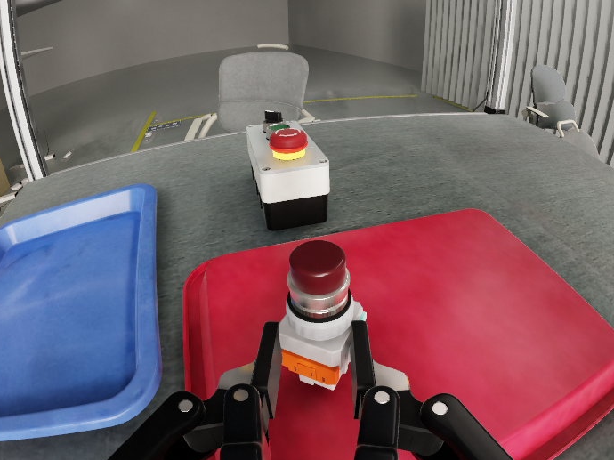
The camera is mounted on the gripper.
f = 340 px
**What advance is still needed to bring the fingertips level with the control box at (296,188)?
a: 38.9 centimeters
b: 20.0 centimeters**
b

**Does the end effector need a leftward or rightward shift to align with the control box at (296,188)?
a: right
b: left**
b

